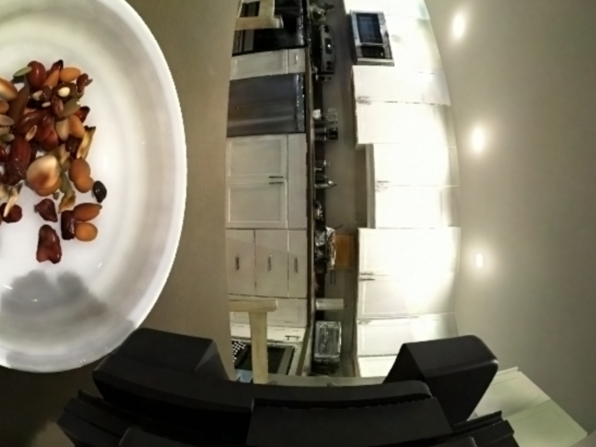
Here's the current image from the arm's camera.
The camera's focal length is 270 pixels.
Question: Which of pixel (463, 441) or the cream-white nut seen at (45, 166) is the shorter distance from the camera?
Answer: pixel (463, 441)

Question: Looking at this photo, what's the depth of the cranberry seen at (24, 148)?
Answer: ~2.8 inches

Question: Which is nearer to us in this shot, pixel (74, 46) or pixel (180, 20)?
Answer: pixel (74, 46)

